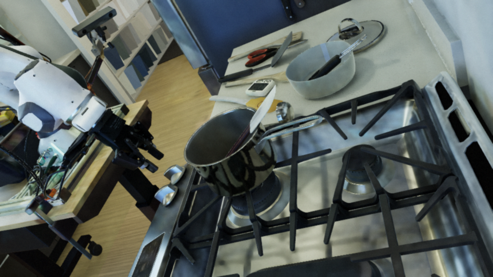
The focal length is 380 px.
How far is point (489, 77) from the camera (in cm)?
58.0
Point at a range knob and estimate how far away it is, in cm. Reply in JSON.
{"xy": [175, 176], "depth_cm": 92.8}
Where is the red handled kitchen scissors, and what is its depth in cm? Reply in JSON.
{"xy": [265, 55], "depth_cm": 127.7}
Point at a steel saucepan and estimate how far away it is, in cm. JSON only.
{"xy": [220, 136], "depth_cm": 83.3}
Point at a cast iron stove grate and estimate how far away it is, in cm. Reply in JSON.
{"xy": [481, 252], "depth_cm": 45.4}
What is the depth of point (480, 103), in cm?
69.8
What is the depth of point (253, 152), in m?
0.69
